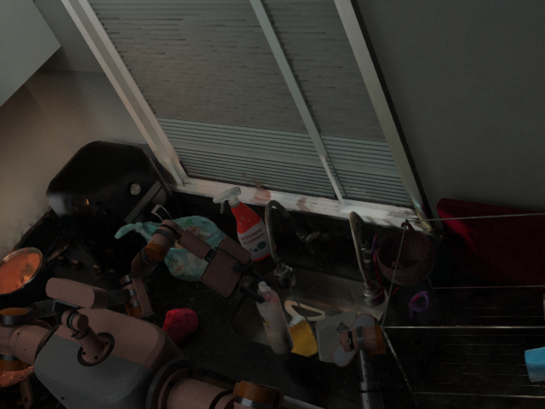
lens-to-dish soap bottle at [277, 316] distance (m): 2.31
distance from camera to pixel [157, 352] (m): 1.88
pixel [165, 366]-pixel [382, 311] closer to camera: pixel [165, 366]
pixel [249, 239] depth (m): 2.70
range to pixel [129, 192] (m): 2.78
